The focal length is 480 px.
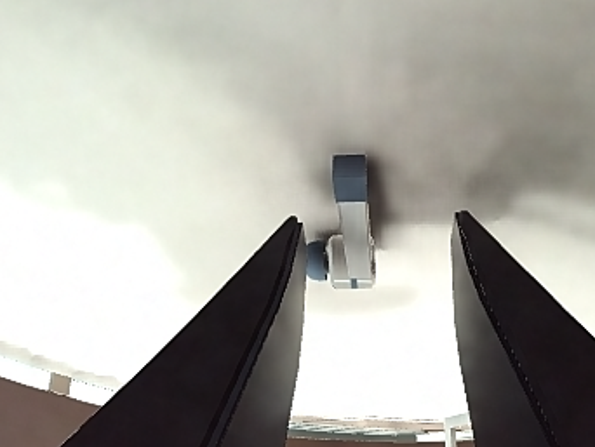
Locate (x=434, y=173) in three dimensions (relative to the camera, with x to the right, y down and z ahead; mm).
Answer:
(27, -10, 91)

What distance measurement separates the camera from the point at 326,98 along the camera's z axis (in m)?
0.075

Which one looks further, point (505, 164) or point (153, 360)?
point (505, 164)

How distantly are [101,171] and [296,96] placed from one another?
0.051 metres

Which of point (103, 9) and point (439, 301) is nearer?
point (103, 9)

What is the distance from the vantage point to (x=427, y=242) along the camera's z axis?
118mm

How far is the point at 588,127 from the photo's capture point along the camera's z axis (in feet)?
0.246

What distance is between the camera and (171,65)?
0.071 metres

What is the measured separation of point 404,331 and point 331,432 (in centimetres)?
62.5

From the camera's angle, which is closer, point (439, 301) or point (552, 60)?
point (552, 60)

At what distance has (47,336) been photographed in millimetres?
270

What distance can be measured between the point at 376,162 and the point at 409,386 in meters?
0.271

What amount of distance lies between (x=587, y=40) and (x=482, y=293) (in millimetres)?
42

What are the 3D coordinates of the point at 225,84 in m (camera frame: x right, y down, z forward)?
(-0.012, -0.022, 0.074)

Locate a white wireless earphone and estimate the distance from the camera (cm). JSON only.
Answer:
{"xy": [345, 268], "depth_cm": 10.8}

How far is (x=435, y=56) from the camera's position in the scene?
65mm

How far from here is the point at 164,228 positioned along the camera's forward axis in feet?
0.396

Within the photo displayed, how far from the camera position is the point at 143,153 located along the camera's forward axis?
0.092 m
